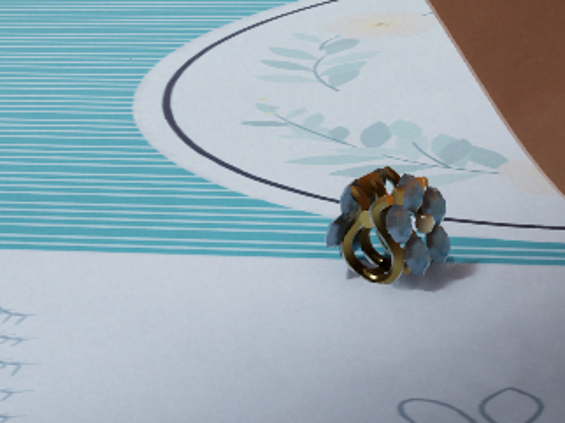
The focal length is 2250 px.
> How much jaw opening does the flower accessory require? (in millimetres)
19 millimeters
